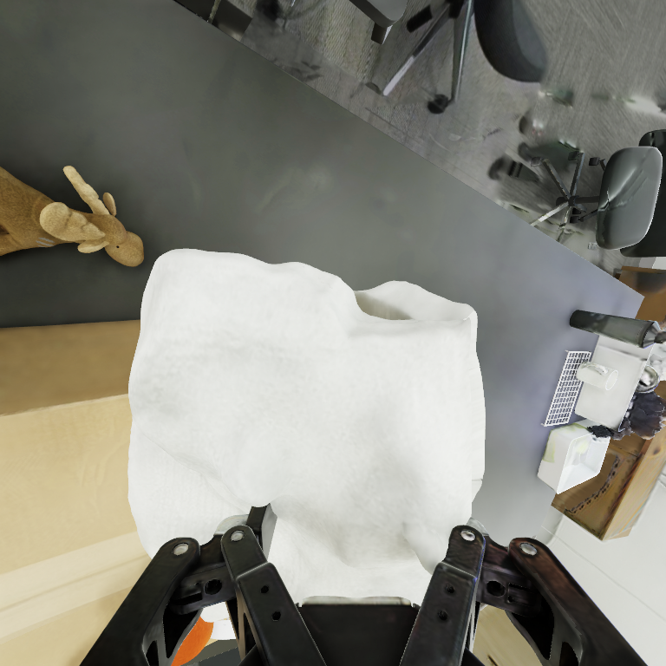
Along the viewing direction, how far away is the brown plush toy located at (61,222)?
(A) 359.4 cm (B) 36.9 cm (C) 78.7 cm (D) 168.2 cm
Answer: B
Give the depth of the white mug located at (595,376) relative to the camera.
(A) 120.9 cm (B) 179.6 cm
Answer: A
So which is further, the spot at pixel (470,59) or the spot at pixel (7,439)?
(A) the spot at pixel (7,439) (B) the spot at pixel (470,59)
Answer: B
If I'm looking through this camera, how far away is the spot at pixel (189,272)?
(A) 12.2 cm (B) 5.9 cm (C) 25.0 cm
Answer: A
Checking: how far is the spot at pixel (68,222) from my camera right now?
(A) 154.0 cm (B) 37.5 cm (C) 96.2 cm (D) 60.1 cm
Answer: B
